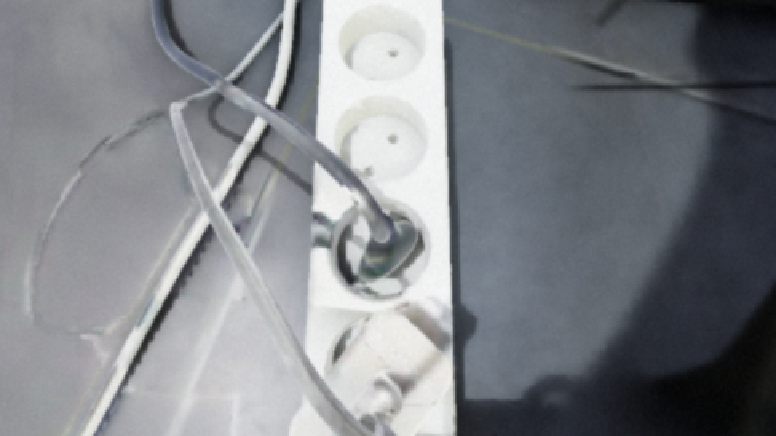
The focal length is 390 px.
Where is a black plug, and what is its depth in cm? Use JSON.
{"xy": [369, 272], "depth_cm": 14.5}
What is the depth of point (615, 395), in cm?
17.4
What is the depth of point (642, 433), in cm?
17.0
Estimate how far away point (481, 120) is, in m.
0.203
